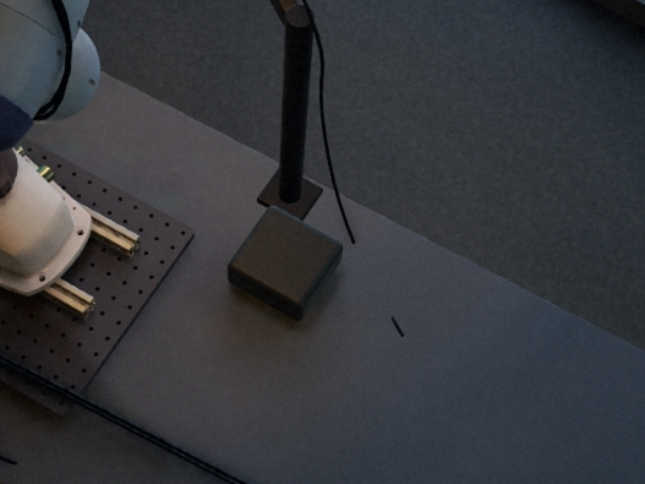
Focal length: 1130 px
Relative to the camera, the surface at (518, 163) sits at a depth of 2.7 metres.
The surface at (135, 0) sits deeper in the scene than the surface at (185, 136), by 1.2 metres.
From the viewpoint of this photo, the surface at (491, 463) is 1.4 metres away.
